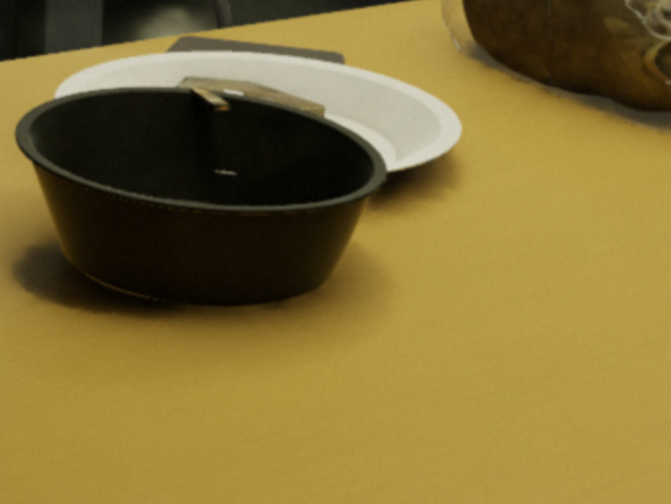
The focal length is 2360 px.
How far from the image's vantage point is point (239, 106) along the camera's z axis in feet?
4.03

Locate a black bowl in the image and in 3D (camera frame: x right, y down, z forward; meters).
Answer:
(182, 216), at (-0.070, -0.016, 1.076)

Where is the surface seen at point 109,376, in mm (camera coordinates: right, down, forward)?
(-99, 54, 1031)

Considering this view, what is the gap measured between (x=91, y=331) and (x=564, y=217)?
1.024ft

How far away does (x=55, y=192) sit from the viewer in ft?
3.64

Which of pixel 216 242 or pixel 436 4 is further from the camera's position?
pixel 436 4

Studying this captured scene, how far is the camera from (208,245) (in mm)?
1087

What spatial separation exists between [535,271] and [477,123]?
24.3cm

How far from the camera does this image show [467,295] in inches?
45.50

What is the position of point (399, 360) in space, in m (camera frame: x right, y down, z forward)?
(0.029, 0.049, 1.074)

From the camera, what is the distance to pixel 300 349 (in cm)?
107.7

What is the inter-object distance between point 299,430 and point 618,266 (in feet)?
0.91

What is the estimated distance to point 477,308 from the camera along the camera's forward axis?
3.743 ft

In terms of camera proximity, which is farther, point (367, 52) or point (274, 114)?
point (367, 52)

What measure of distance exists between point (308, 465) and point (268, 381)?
3.29 inches

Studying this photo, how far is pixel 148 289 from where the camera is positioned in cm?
110.8

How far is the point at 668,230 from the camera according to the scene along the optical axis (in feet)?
4.16

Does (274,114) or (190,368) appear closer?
(190,368)
